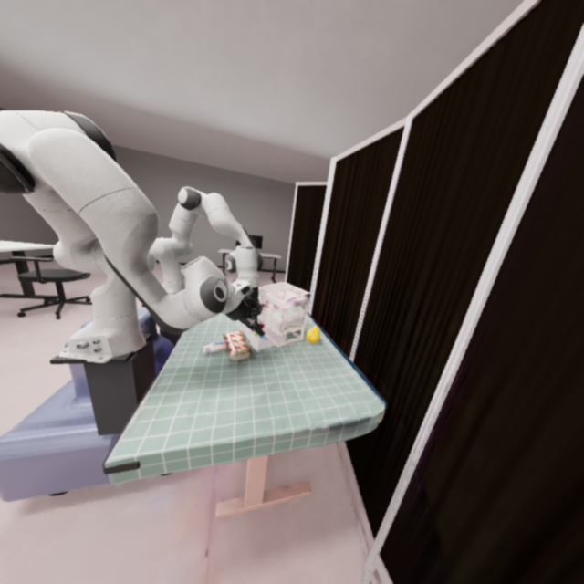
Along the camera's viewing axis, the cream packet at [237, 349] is 697 mm out.
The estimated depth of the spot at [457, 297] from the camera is 475 mm.
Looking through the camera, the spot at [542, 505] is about 314 mm away.
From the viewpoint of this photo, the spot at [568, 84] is 304 mm away.
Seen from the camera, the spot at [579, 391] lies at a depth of 284 mm.
